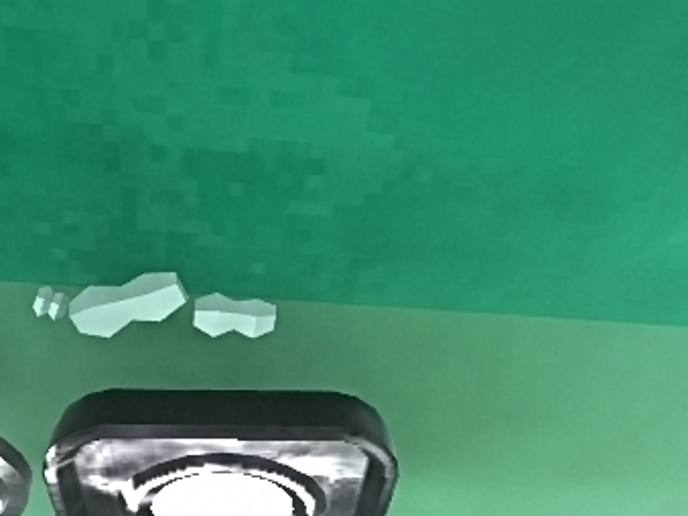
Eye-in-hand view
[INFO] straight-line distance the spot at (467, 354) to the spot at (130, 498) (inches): 3.3
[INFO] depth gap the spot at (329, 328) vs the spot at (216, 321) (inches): 2.5
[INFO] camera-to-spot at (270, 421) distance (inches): 2.9
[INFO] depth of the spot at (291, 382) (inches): 5.5
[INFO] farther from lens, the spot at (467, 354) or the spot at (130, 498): spot at (467, 354)
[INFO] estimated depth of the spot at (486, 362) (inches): 5.6
